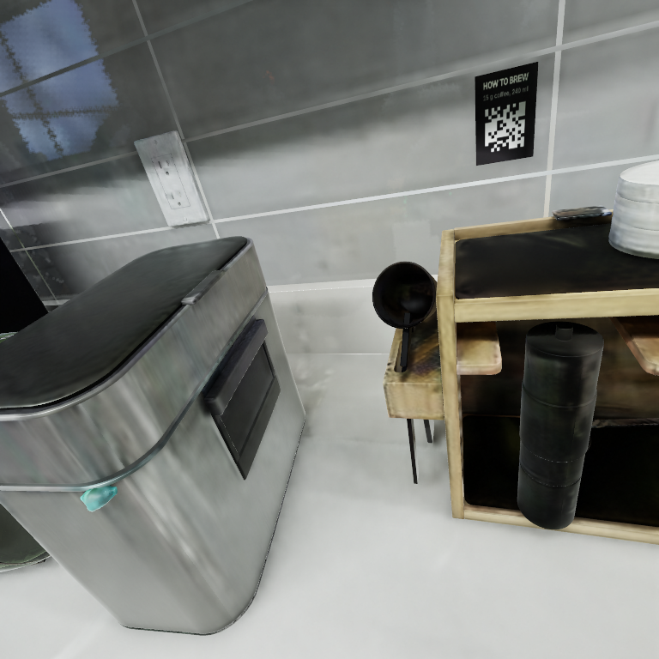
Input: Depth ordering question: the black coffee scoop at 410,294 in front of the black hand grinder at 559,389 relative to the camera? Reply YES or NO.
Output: NO
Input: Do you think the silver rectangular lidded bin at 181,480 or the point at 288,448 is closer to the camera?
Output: the silver rectangular lidded bin at 181,480
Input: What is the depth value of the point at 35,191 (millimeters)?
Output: 581 millimetres
